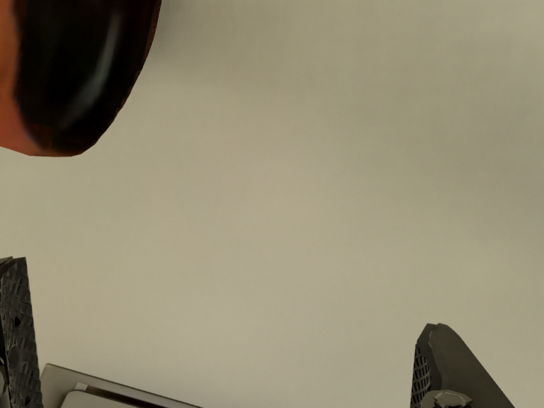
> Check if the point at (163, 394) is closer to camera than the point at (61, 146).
no
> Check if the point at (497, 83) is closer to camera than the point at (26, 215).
yes
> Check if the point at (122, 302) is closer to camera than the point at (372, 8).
no
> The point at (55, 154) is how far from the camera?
I'd say 8.3 inches.
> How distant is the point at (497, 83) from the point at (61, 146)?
I get 7.7 inches.
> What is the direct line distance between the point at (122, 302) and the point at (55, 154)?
My estimate is 7.6 inches.
